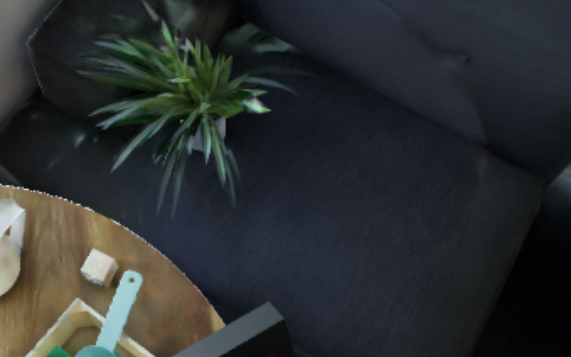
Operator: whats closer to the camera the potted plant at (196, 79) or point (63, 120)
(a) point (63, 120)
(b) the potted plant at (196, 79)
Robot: (b)
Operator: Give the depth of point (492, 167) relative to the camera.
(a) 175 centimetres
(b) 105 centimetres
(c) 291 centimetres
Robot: (a)
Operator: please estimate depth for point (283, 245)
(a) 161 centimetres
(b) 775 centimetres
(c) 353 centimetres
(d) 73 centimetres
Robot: (a)
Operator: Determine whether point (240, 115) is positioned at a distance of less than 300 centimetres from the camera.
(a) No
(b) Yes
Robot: (b)
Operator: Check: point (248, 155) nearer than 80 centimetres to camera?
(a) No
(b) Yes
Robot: (a)
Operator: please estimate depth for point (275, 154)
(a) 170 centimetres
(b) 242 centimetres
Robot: (a)
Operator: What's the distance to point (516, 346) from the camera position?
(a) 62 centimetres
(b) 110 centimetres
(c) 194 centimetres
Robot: (c)
